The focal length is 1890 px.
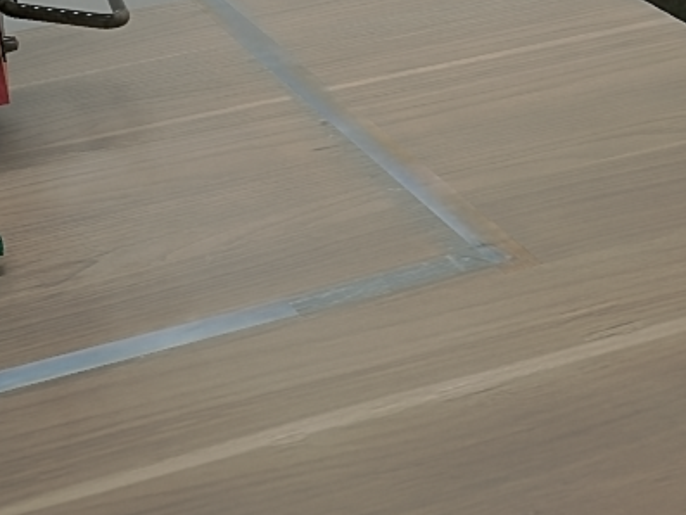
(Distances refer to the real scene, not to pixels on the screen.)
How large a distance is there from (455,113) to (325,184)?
3.99 inches

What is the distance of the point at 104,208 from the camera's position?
892mm

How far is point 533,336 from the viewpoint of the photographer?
0.724 metres

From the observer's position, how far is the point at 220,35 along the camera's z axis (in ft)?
3.669

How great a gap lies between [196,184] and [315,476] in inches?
11.24

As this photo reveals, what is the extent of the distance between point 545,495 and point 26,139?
1.492ft

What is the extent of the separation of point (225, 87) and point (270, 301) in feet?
0.909

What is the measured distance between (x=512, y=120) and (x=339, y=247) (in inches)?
6.29

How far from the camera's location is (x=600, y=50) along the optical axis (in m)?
1.022

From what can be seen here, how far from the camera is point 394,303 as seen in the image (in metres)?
0.765

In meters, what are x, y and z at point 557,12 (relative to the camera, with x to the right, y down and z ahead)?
(0.124, -0.142, 1.092)

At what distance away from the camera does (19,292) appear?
0.816 m

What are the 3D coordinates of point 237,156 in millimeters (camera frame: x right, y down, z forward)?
(-51, -49, 935)

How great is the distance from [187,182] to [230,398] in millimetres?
223

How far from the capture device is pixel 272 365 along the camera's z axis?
2.388 ft

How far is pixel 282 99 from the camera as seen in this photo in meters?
1.004

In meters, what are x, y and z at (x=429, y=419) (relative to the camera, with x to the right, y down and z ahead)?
(0.031, 0.057, 0.676)

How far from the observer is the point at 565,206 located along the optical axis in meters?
0.834
